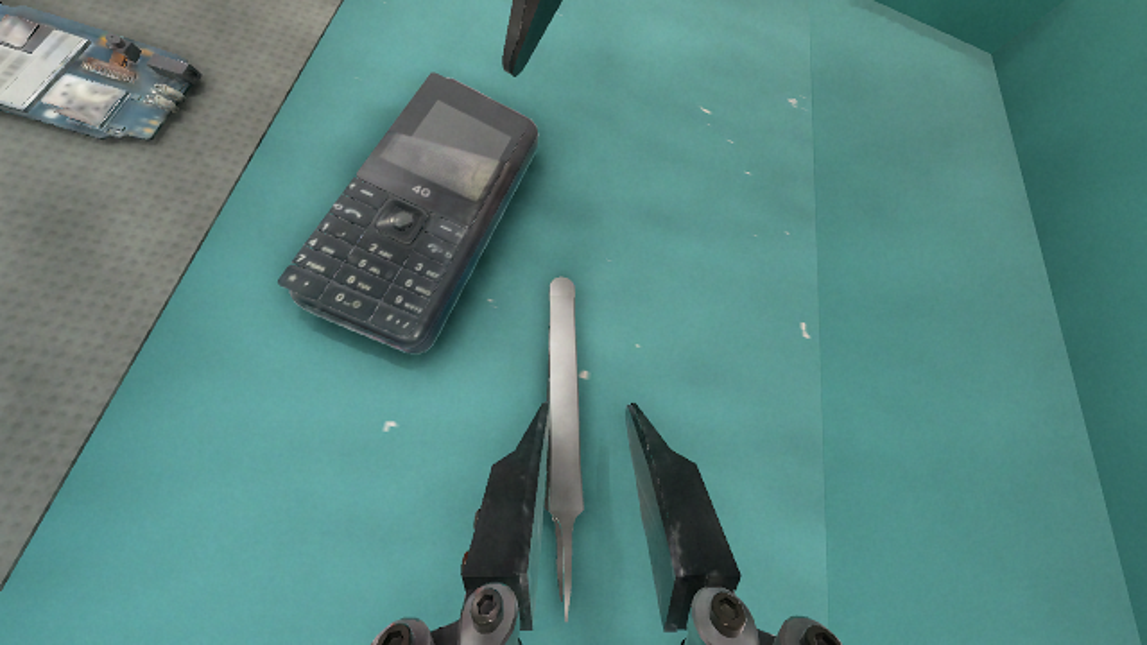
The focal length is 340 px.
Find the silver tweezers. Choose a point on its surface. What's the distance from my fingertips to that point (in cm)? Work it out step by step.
Where the fingertips would meet: pixel (588, 409), depth ≈ 12.1 cm
Silver tweezers: pixel (565, 463), depth ≈ 12.9 cm
Ahead = object depth − fingertip depth = 12.9 − 12.1 = 0.8 cm
Right of the fingertips ≈ -0.8 cm
Down from the fingertips ≈ 2.4 cm
Distance = √(ahead² + right² + down²) = √(0.8² + (-0.8)² + 2.4²) = 2.7 cm
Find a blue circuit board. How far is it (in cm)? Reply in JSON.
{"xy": [56, 88], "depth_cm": 13.3}
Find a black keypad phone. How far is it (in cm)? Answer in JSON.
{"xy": [423, 244], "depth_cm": 13.7}
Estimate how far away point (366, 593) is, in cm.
11.7
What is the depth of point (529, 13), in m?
0.087
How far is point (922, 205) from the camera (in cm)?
23.5
